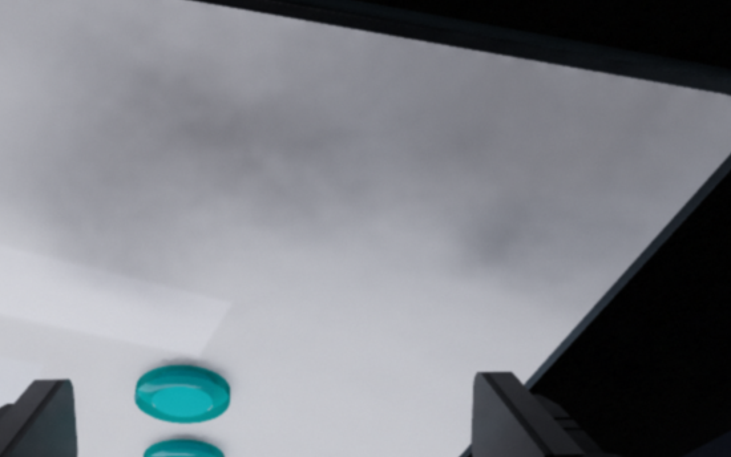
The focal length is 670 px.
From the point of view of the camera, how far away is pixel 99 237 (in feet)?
0.496

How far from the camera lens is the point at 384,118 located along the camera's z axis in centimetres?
13.6

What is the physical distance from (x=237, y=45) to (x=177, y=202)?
4.2 centimetres

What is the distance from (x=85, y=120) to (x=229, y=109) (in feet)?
0.094

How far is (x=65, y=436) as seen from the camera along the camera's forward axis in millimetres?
131

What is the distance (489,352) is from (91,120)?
0.430ft

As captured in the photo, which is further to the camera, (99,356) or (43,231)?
(99,356)

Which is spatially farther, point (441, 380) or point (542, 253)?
point (441, 380)

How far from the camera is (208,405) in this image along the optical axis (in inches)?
7.83

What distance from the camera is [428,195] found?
0.153m

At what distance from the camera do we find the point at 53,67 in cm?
11.8

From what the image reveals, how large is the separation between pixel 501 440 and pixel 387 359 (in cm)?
7.3

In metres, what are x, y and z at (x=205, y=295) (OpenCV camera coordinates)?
(-0.042, 0.017, 0.171)

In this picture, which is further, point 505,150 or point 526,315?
point 526,315

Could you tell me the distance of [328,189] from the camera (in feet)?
0.486

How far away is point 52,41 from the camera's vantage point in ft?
0.375

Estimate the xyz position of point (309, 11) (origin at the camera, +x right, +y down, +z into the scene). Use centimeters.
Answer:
(-1.0, -3.8, 11.6)

